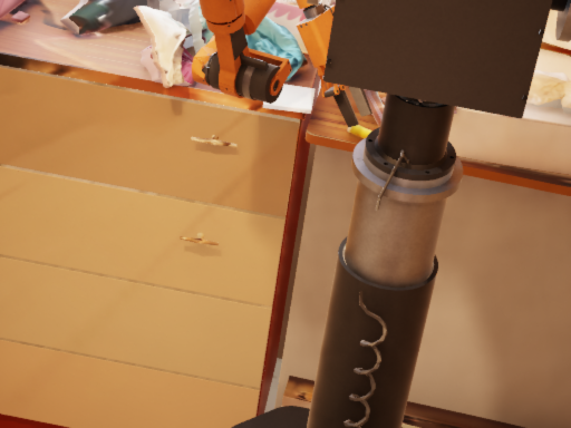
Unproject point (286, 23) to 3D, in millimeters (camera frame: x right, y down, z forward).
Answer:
(1, -355, 2712)

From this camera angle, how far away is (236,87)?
7.438 feet

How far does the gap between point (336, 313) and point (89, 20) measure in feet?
2.622

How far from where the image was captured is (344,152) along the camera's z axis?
8.524 ft

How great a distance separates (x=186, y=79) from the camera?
8.473ft

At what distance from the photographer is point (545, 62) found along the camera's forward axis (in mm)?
2754

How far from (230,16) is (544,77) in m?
0.727

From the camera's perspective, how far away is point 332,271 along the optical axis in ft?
9.031

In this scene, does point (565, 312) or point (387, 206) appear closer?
point (387, 206)

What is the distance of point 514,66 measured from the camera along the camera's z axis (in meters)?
1.928

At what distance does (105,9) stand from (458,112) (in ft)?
2.267

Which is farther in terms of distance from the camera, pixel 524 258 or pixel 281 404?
pixel 281 404

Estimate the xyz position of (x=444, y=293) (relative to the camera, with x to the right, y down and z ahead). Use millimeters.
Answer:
(299, 150, 2733)

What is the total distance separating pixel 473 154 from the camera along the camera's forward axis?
2556 millimetres

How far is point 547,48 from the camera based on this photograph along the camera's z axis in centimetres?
277.6

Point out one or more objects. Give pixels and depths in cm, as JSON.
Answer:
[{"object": "crumpled cloth", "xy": [174, 39], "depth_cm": 256.6}]

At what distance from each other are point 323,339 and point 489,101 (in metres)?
0.555

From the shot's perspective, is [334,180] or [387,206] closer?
[387,206]
